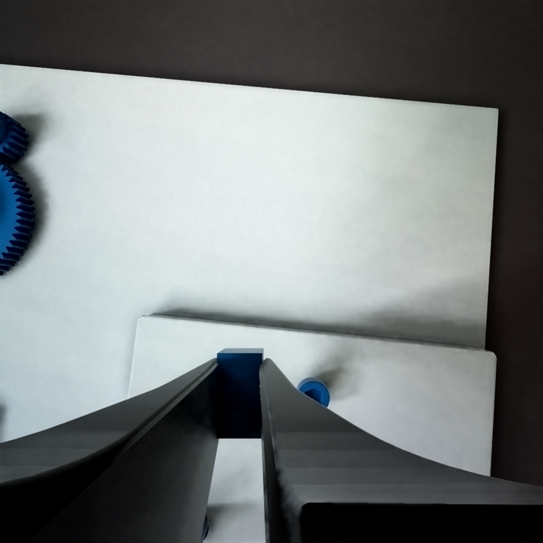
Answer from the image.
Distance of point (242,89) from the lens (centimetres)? Approximately 17.7 cm.
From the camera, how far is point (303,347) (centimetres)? Approximately 15.4 cm.
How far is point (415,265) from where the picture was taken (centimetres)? Approximately 17.0 cm.
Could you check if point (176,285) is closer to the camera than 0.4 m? Yep.
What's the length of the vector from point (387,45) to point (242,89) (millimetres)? Approximately 76 mm.
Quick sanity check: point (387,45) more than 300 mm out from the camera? Nope.
